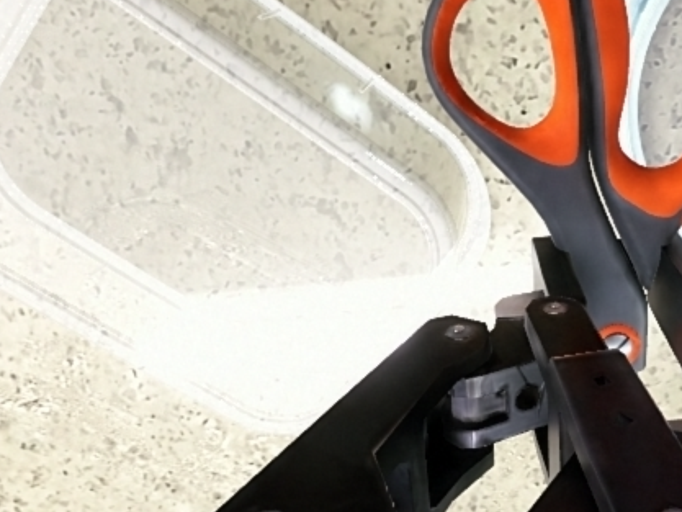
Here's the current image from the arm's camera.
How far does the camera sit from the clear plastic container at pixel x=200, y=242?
222 millimeters
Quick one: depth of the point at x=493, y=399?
117 millimeters
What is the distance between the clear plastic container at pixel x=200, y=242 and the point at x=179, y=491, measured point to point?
165 millimeters
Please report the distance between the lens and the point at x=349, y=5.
241 millimeters
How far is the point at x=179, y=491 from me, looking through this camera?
340 millimeters
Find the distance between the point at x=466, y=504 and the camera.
318 millimeters
